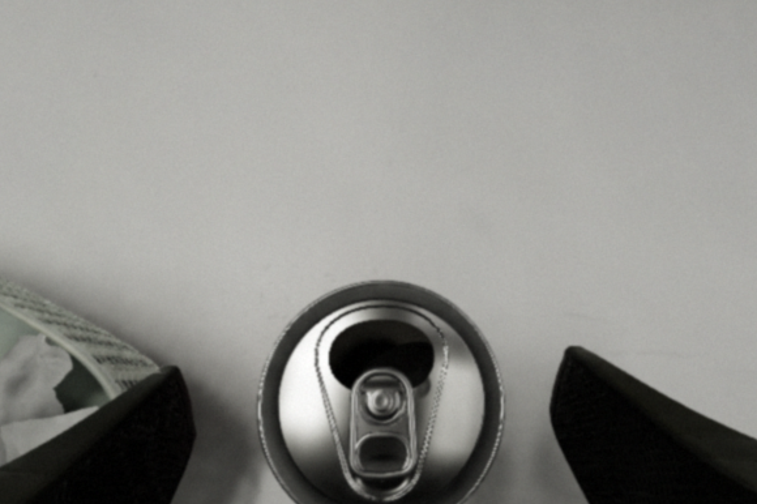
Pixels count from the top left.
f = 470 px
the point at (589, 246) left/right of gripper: right
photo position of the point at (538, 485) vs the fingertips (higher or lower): lower
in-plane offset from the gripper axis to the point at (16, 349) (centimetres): left: 17 / down: 4
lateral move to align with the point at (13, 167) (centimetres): left: 20
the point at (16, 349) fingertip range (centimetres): 20
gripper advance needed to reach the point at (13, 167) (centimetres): 18
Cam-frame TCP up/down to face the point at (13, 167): up
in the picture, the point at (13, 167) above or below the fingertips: above
